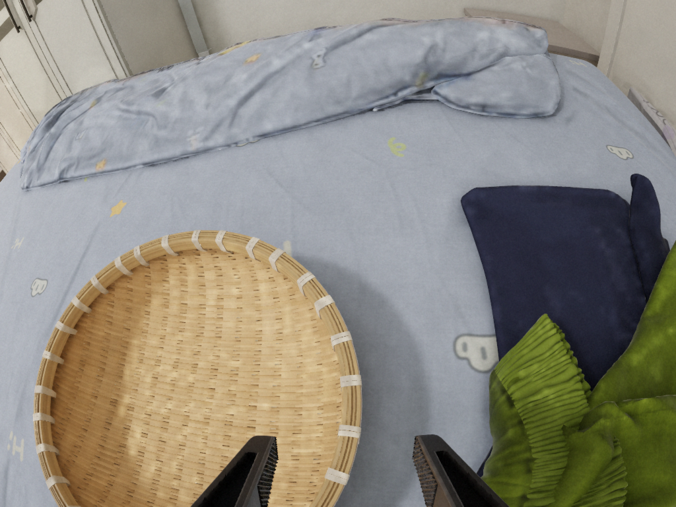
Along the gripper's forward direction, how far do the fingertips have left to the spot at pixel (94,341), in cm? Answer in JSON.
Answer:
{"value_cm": 16.3}
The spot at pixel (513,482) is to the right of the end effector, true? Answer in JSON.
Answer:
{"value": true}
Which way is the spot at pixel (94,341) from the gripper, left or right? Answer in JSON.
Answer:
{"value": "left"}
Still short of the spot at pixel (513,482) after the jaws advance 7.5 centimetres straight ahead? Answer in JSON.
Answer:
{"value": false}
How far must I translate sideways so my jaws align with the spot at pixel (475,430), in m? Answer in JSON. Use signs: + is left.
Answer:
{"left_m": -0.103}
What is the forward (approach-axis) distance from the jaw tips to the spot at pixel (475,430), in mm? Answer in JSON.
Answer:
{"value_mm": 118}
